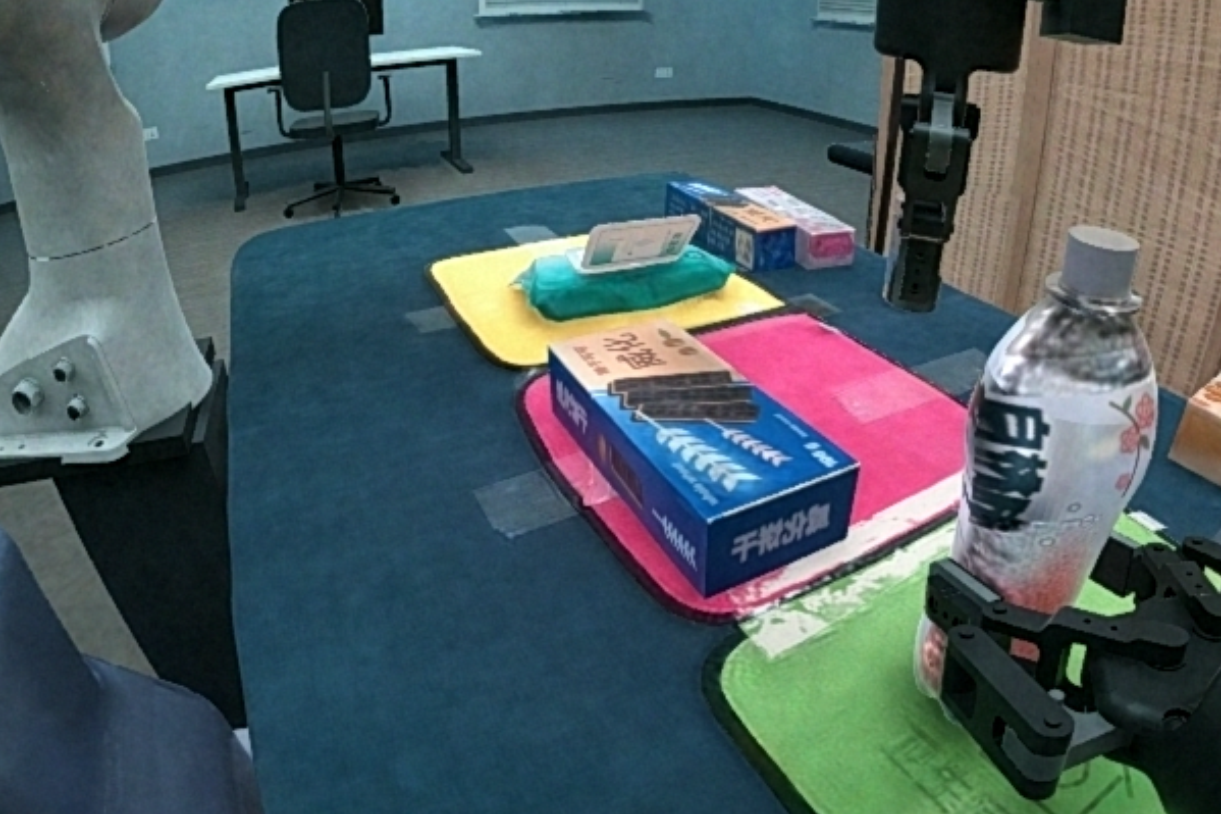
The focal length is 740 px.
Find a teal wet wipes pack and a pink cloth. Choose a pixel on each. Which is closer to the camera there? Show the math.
Teal wet wipes pack: at (641, 247), depth ≈ 64.9 cm
Pink cloth: at (889, 433), depth ≈ 49.6 cm
Compare the depths: 49.6 < 64.9
Closer: pink cloth
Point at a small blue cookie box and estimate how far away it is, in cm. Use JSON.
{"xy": [757, 249], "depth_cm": 76.0}
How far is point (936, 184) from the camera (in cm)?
30.9
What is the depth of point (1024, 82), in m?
1.198
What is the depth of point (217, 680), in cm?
52.1
